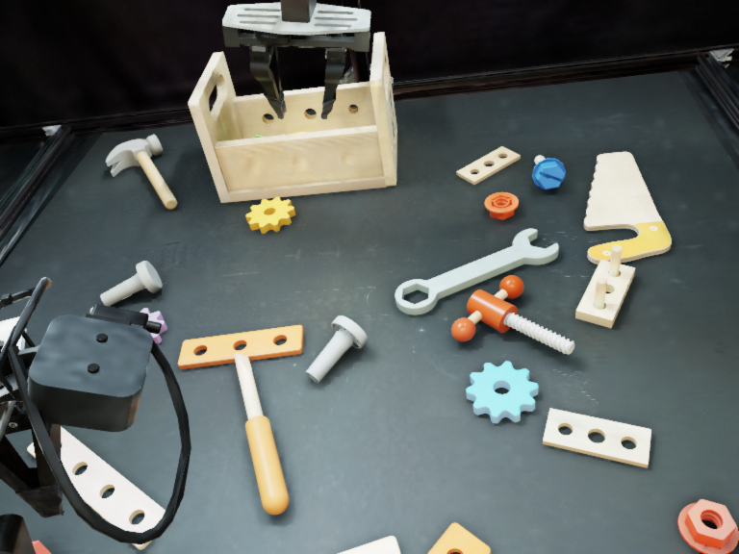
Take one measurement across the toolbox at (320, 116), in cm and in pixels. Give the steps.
Real size ≈ 21.4 cm
Opposite edges: (197, 132), (394, 108)
Apparent size = √((394 − 197)² + (132 − 108)²) = 198 px
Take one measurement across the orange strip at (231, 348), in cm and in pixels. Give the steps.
Real size ≈ 11.1 cm
Opposite edges: (179, 355), (303, 339)
Apparent size = √((303 − 179)² + (355 − 339)²) = 125 px
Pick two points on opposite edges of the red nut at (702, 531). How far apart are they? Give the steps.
Real size ≈ 3.1 cm
Opposite edges: (685, 540), (732, 517)
Apparent size = √((732 − 685)² + (540 − 517)²) = 52 px
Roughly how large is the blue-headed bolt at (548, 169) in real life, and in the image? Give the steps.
Real size ≈ 3.2 cm
Opposite edges: (544, 189), (551, 158)
Apparent size = √((551 − 544)² + (189 − 158)²) = 32 px
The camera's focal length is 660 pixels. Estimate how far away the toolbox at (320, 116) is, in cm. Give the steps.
Depth = focal length × real size / apparent size = 660 × 21.4 / 198 = 71.3 cm
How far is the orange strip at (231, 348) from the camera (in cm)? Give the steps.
Depth = focal length × real size / apparent size = 660 × 11.1 / 125 = 58.6 cm
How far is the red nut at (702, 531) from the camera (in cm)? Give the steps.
Depth = focal length × real size / apparent size = 660 × 3.1 / 52 = 39.3 cm
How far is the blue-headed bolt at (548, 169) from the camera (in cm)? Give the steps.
Depth = focal length × real size / apparent size = 660 × 3.2 / 32 = 66.0 cm
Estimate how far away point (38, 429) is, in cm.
28.2
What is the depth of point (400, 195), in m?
0.73
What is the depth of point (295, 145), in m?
0.71
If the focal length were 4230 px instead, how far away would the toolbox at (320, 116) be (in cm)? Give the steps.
Depth = focal length × real size / apparent size = 4230 × 21.4 / 198 = 457.2 cm
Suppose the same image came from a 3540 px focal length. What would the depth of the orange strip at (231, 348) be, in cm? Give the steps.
Depth = focal length × real size / apparent size = 3540 × 11.1 / 125 = 314.4 cm
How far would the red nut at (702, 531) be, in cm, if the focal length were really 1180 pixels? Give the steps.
Depth = focal length × real size / apparent size = 1180 × 3.1 / 52 = 70.3 cm
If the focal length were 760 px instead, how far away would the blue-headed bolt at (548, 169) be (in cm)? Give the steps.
Depth = focal length × real size / apparent size = 760 × 3.2 / 32 = 76.0 cm
